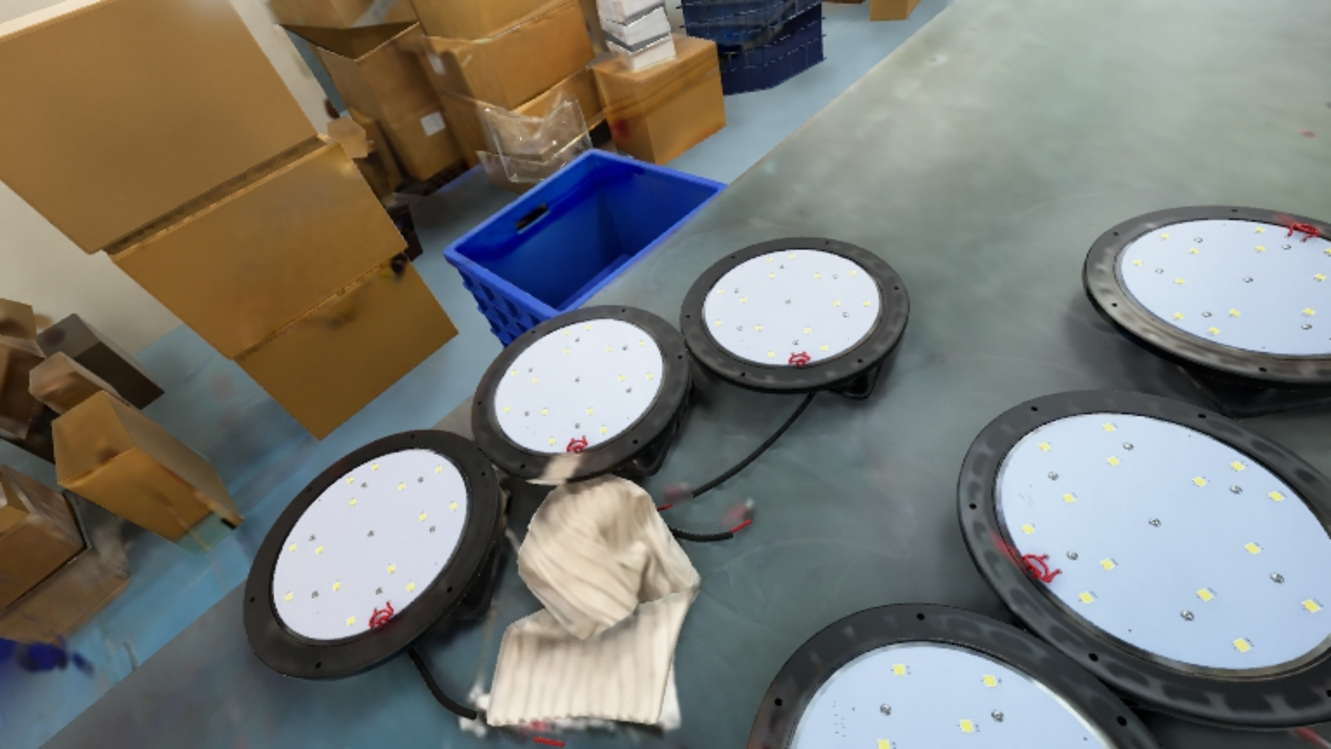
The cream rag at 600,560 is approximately 103 mm in width.
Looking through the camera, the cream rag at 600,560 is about 397 mm away.
